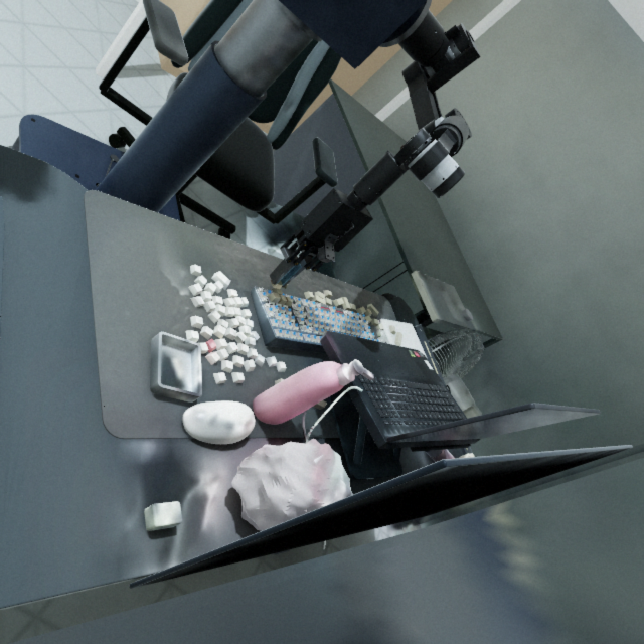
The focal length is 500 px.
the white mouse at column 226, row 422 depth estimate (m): 0.7
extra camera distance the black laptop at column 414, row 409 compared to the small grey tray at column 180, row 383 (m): 0.2
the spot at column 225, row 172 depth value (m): 1.7
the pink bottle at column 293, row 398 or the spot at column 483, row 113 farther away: spot at column 483, row 113
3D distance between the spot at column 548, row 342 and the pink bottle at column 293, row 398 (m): 1.6
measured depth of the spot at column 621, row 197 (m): 2.0
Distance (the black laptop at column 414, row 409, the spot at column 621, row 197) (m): 1.6
